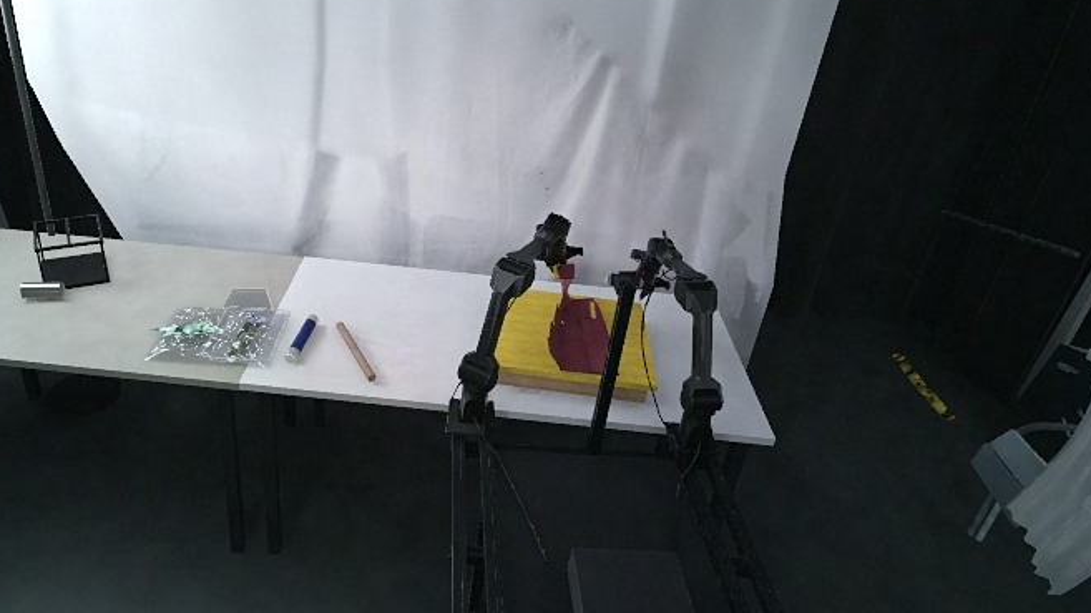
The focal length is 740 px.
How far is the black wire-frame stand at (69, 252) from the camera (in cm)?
257.4
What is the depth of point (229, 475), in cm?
230.9
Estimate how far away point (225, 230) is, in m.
2.828
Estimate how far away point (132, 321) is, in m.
2.304
